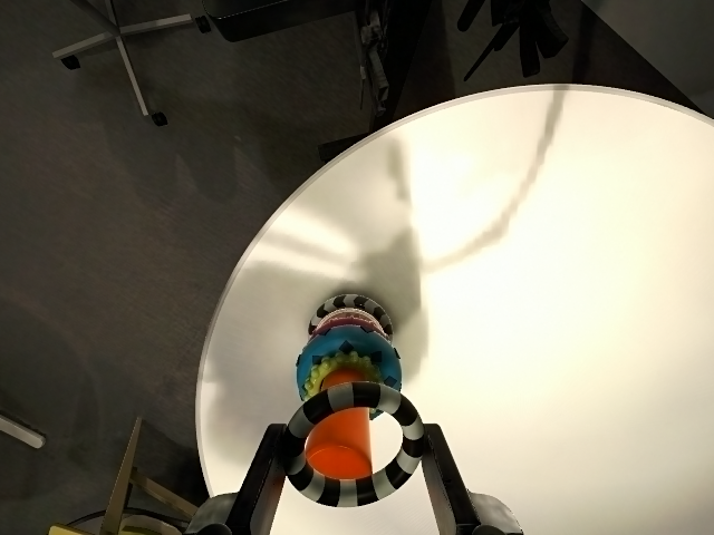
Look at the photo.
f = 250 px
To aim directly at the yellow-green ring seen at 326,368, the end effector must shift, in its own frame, down.
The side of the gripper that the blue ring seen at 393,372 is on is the right.
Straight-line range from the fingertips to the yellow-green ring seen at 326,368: 9.1 centimetres.
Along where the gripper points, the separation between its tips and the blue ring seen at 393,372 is 10.0 centimetres.
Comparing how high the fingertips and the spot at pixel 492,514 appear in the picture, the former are higher.
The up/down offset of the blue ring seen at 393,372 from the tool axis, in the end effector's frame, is 3.5 centimetres down.
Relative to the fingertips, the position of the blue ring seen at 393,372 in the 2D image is higher.
